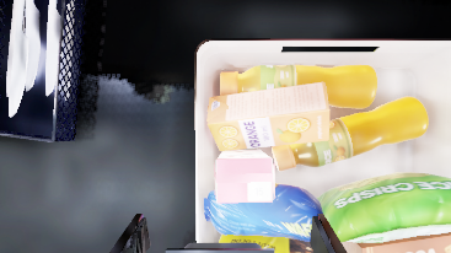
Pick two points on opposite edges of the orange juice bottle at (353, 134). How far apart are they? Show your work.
Real span ≈ 14.1 cm
Opposite edges: (293, 153), (426, 112)
Apparent span = √((426 - 293)² + (153 - 112)²) = 139 px
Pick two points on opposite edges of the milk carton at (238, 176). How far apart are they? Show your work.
Real span ≈ 4.9 cm
Opposite edges: (214, 176), (275, 176)
Apparent span = 275 - 214 = 61 px
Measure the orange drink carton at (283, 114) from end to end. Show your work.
Real span ≈ 11.6 cm
Opposite edges: (207, 123), (329, 110)
Apparent span = √((329 - 207)² + (123 - 110)²) = 123 px
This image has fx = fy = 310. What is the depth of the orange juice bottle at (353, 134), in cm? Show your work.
Distance = focal length × real span / apparent span = 310 × 14.1 / 139 = 31.4 cm
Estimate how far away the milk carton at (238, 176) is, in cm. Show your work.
Distance = focal length × real span / apparent span = 310 × 4.9 / 61 = 24.9 cm
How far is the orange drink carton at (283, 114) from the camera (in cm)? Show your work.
Distance = focal length × real span / apparent span = 310 × 11.6 / 123 = 29.2 cm
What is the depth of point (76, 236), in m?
0.388
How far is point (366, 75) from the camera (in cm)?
32.0
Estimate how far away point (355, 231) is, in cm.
24.1
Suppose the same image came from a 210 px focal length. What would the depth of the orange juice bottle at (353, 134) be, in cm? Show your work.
Distance = focal length × real span / apparent span = 210 × 14.1 / 139 = 21.3 cm
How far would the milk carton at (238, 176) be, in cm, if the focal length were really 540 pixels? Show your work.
Distance = focal length × real span / apparent span = 540 × 4.9 / 61 = 43.4 cm
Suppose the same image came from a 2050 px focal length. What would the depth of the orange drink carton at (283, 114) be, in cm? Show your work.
Distance = focal length × real span / apparent span = 2050 × 11.6 / 123 = 193.3 cm
